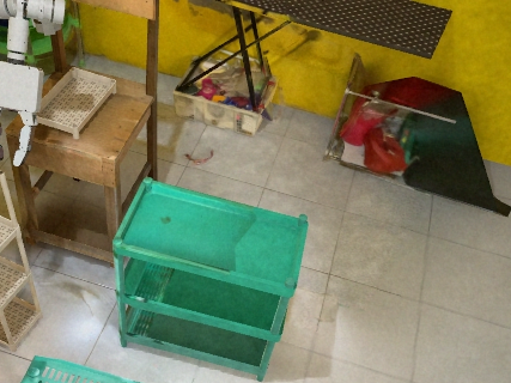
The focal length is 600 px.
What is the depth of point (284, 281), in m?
1.91
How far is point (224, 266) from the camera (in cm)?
191.9
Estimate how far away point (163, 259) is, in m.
1.88
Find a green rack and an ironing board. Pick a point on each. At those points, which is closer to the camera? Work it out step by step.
Green rack: at (226, 316), depth ~ 216.0 cm
Ironing board: at (347, 18), depth ~ 261.8 cm
Depths: 216.0 < 261.8
Answer: green rack
